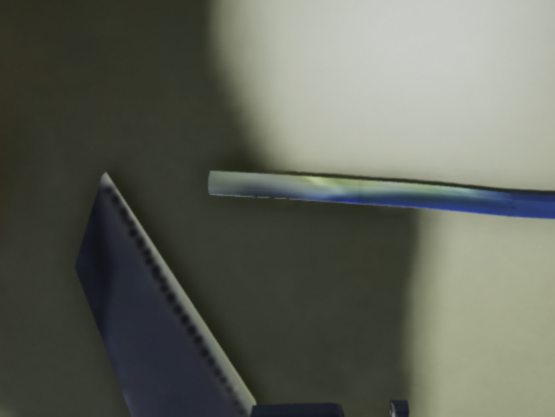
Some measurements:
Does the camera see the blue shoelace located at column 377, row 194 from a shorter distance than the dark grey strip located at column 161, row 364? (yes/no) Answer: Yes.
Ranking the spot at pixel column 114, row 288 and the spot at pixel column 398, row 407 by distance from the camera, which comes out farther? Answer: That's the spot at pixel column 114, row 288.
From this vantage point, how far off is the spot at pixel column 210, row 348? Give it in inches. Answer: Looks like 6.2 inches.
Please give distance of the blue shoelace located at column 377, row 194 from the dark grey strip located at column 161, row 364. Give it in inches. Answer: 3.1 inches or so.
